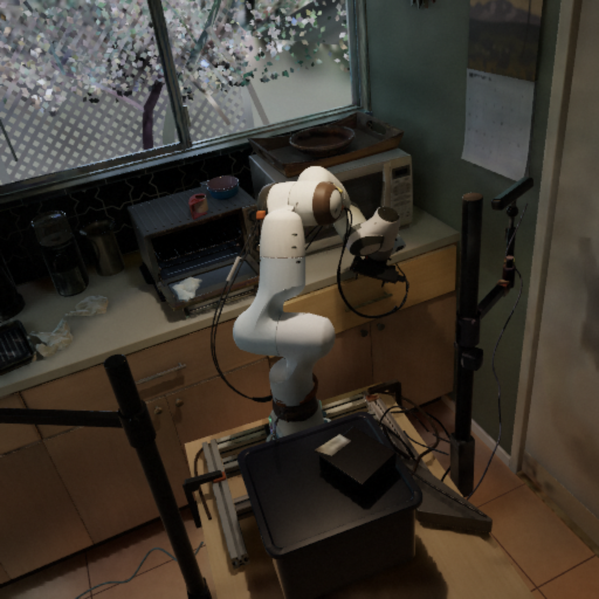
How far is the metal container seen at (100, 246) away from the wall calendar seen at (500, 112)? 148 cm
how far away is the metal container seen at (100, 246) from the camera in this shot 222 cm
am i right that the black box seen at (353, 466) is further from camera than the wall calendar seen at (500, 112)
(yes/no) no
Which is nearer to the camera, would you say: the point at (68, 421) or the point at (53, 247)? the point at (68, 421)
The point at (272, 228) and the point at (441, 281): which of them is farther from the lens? the point at (441, 281)
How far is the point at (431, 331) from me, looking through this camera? 246 cm
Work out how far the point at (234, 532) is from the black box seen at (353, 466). 37 cm
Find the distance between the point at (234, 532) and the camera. 140 cm
